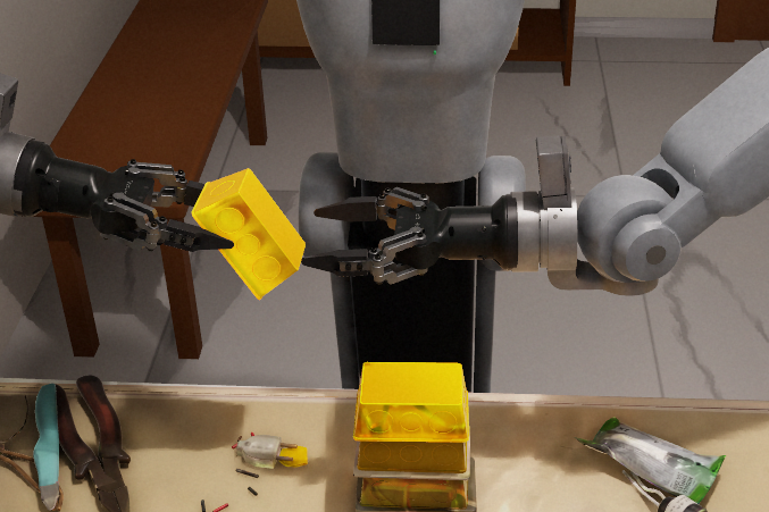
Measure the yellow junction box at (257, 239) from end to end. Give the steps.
Physical span ≈ 11.4 cm
Opposite edges: (212, 181), (287, 278)
Apparent span = √((287 − 212)² + (278 − 181)²) = 123 px
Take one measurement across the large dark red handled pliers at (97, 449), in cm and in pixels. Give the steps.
Physical span ≈ 5.3 cm
Opposite edges: (69, 458), (122, 442)
Apparent span = √((122 − 69)² + (458 − 442)²) = 55 px
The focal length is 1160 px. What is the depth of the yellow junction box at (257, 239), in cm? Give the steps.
Distance from the camera = focal length × physical span ÷ apparent span = 1160 × 11.4 ÷ 123 = 107.5 cm
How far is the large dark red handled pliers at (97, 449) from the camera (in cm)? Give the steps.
Distance from the camera = focal length × physical span ÷ apparent span = 1160 × 5.3 ÷ 55 = 111.8 cm
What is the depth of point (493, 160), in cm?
141.3
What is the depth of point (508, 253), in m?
1.04
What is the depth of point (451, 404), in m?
1.04
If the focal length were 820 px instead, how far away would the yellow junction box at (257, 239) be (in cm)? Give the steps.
Distance from the camera = focal length × physical span ÷ apparent span = 820 × 11.4 ÷ 123 = 76.0 cm
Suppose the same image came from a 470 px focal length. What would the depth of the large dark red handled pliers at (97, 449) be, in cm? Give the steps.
Distance from the camera = focal length × physical span ÷ apparent span = 470 × 5.3 ÷ 55 = 45.3 cm
